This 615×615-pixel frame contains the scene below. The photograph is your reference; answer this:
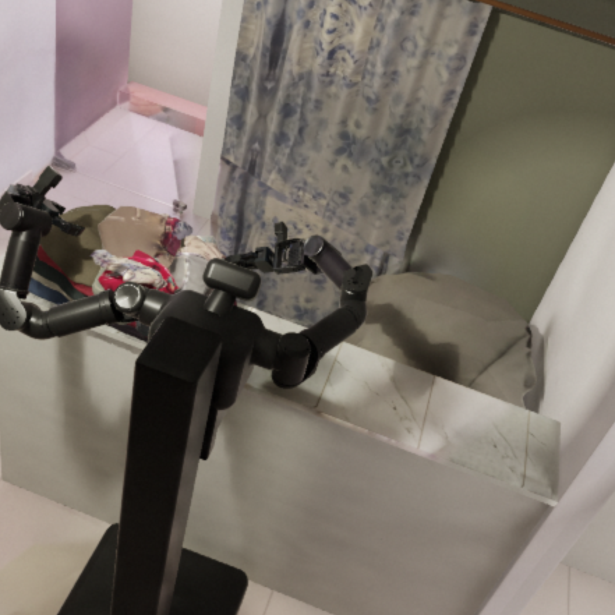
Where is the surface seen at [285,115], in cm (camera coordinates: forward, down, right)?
(325.7, -83.8, -9.7)

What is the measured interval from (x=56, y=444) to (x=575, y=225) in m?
2.34

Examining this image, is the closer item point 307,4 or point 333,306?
point 307,4

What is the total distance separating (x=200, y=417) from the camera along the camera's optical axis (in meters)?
1.87

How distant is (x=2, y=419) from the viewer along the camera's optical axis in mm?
2957

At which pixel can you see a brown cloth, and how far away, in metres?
(123, 236), 2.381 metres

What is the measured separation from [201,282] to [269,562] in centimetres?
127.3

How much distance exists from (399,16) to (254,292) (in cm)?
148.2

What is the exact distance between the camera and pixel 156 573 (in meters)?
2.19

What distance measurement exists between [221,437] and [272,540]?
537 mm

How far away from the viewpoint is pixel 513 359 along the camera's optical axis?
289.6 cm

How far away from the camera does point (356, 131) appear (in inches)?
126.78

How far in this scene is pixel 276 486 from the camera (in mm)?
2701

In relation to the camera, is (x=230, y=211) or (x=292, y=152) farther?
(x=230, y=211)

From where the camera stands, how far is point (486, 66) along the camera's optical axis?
2997mm

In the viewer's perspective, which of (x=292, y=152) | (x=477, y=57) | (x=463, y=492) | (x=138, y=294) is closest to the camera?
(x=138, y=294)

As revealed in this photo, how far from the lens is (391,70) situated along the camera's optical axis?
9.888 feet

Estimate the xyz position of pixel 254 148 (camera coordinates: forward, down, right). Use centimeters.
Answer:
(340.5, -72.2, -24.1)
